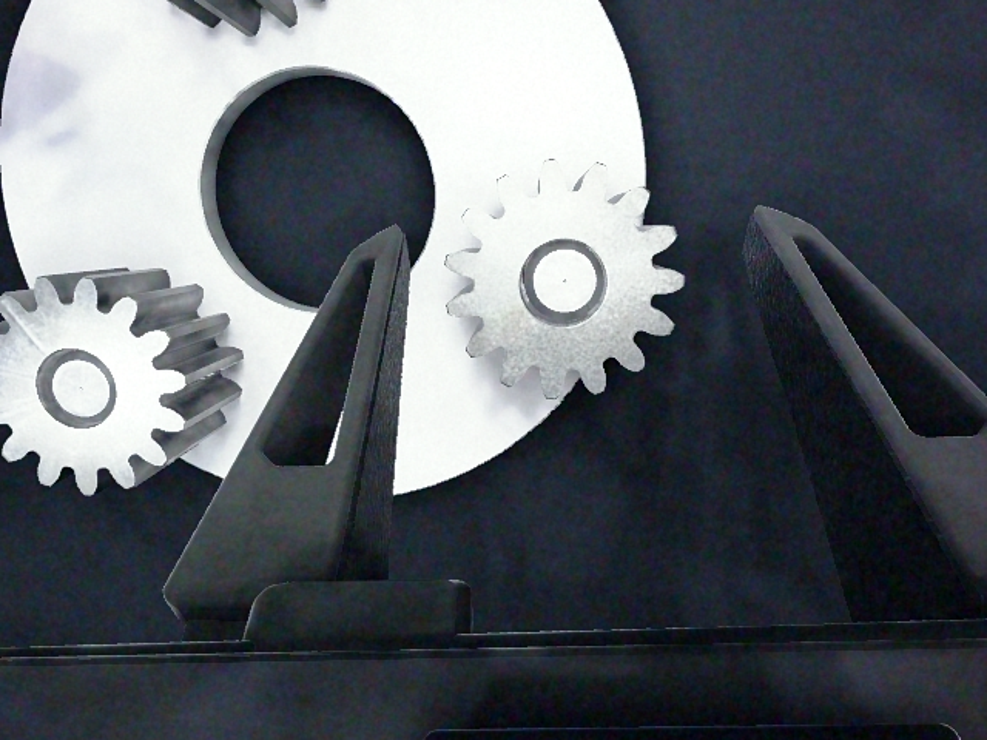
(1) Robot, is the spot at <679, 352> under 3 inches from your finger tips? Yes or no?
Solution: yes
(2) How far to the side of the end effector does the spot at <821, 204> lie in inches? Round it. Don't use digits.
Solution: right: two inches
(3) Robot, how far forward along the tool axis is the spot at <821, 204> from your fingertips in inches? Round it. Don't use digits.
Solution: one inch
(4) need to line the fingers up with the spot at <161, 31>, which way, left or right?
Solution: left
